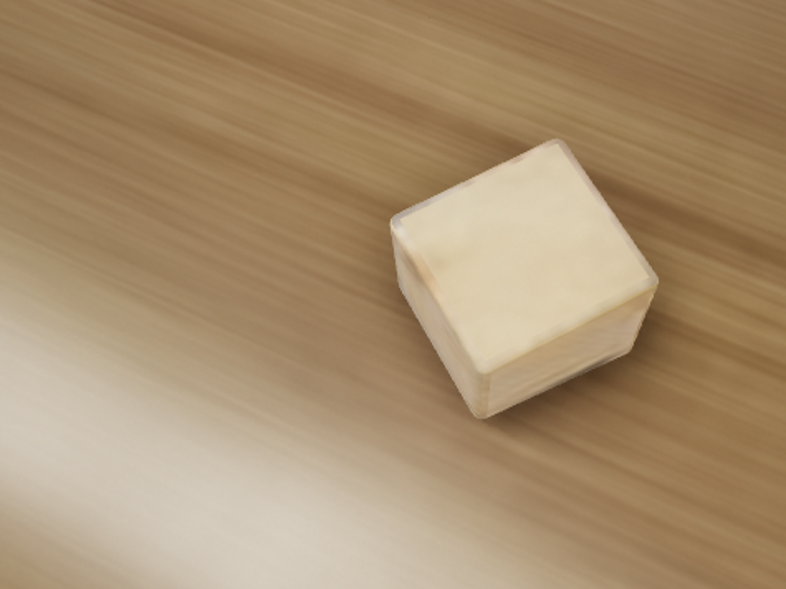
| the wooden cube width | 3.8cm |
| the wooden cube camera range | 14.1cm |
